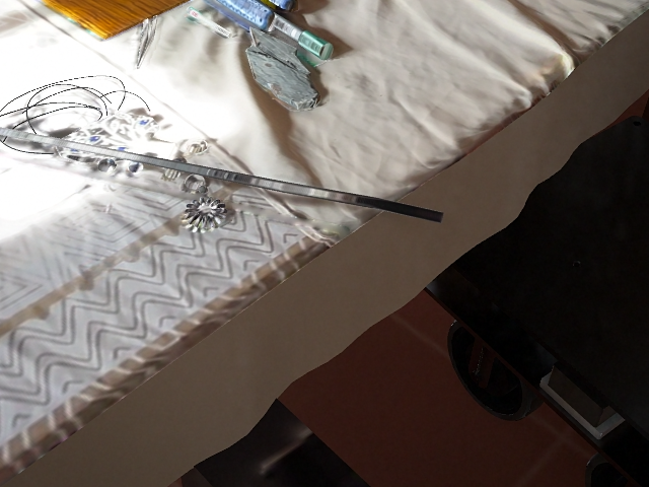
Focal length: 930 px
Q: Determine whether the round metal jewellery located at <194, 212> or the marker located at <284, 27> is closer to the camera.
1) the marker 2) the round metal jewellery
A: 2) the round metal jewellery
Q: depth of the long thin metal rod located at <56, 142>
1) 65.6 inches 2) 30.7 inches 3) 140.0 inches
A: 2) 30.7 inches
Q: How far is the surface at <566, 295> from where the picture was taken?
1) 23.0 inches 2) 48.7 inches
A: 2) 48.7 inches
